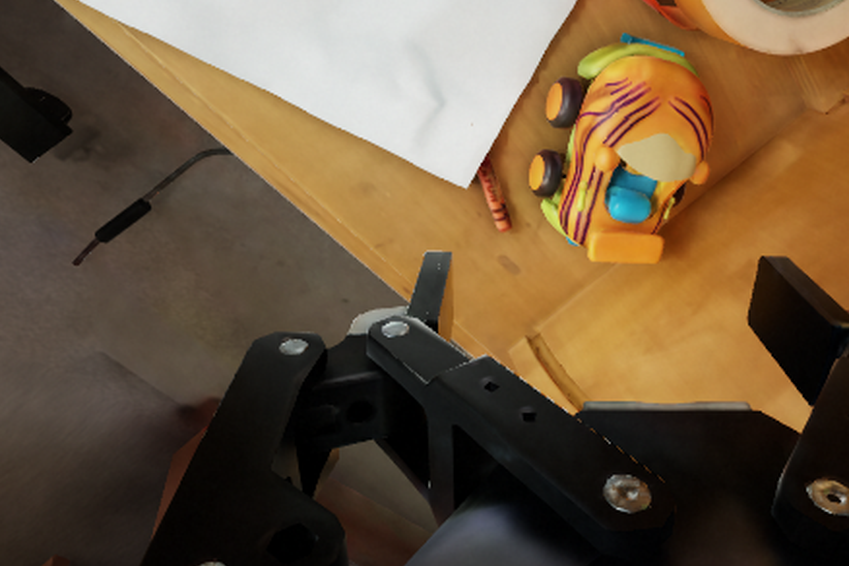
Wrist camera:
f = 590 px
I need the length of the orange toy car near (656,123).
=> It's about 12.6 cm long.
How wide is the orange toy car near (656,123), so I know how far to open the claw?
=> Close to 8.0 cm.
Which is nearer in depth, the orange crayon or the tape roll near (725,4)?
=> The tape roll, it seems.
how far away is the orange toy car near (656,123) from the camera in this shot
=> Around 31.1 cm.
